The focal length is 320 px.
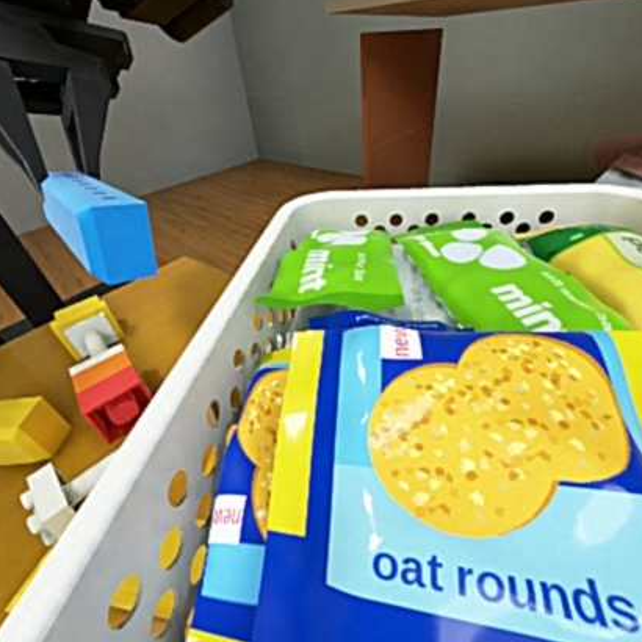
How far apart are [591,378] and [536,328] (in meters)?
0.036

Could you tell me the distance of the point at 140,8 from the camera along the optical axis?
0.312 metres

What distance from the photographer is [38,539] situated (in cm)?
17.5

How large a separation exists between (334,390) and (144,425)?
4.8 cm

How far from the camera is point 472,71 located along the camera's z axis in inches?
53.49

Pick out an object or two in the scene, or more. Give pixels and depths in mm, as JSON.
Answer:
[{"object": "long blue brick", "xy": [102, 246], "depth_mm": 129}, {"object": "green snack packet", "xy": [335, 273], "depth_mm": 127}]

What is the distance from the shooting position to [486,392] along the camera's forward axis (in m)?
0.070

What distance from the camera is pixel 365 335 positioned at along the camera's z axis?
2.97 inches

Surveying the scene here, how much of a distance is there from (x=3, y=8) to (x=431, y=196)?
24.4 cm

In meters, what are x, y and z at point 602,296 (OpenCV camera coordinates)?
(0.109, -0.012, 0.124)

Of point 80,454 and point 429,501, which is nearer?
point 429,501

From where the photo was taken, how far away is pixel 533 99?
1275 millimetres

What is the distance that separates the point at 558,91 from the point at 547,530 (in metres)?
1.775

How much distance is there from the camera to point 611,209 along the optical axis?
0.173 m

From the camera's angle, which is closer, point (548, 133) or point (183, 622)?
point (183, 622)

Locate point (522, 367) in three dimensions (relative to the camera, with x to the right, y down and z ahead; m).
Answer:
(0.045, 0.009, 0.073)

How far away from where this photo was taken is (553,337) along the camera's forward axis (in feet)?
0.255

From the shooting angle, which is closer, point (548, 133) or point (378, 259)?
point (378, 259)
